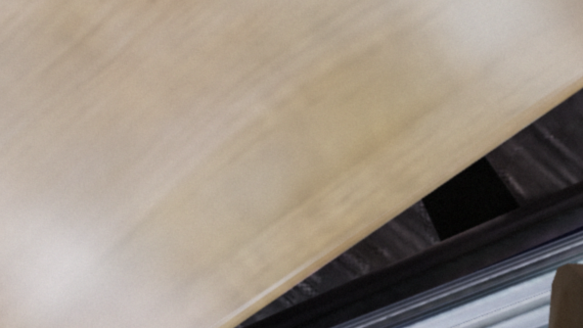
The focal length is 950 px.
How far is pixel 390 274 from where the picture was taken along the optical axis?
0.485 meters

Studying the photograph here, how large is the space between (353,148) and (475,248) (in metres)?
0.172

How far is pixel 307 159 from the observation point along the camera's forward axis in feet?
1.053

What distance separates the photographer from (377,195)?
32.7 cm

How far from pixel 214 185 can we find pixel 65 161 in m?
0.051

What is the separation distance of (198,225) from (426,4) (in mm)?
107

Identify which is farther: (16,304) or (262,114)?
(16,304)

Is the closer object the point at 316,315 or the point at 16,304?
the point at 16,304

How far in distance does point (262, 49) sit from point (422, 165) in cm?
6.8

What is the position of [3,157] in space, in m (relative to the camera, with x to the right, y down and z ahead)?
(-0.097, -0.002, 0.315)

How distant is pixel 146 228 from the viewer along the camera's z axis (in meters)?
0.327

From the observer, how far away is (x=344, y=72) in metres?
0.311

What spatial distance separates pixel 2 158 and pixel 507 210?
1.472 ft

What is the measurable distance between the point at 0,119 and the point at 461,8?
155 mm

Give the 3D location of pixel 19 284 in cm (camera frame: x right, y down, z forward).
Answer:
(-9.7, 4.3, 33.2)

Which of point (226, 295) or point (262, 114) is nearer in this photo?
point (262, 114)

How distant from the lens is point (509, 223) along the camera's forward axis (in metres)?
0.478

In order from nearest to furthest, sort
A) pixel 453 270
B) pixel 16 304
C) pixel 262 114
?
pixel 262 114 < pixel 16 304 < pixel 453 270

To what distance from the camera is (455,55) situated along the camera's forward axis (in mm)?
311

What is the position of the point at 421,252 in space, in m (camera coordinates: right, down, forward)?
(0.066, 0.045, 0.492)

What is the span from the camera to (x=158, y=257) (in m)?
0.331

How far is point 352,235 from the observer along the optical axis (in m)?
0.332

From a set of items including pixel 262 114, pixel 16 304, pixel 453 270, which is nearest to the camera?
pixel 262 114
